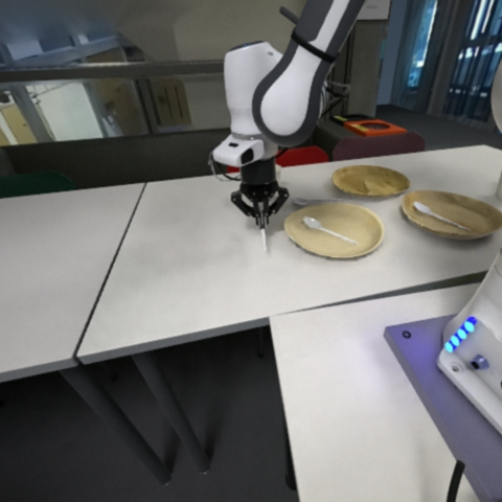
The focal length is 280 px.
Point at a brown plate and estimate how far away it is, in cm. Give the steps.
Position in the image: (368, 183)
Opposite edges: (332, 181), (409, 181)
Apparent span = 409 - 332 = 77 px
Actual span ~ 25.9 cm
Distance from the camera = focal length * actual span / apparent span = 280 * 25.9 / 77 = 94.2 cm
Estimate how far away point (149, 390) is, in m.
1.159
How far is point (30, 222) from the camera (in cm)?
80.7
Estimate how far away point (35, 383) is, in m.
1.198
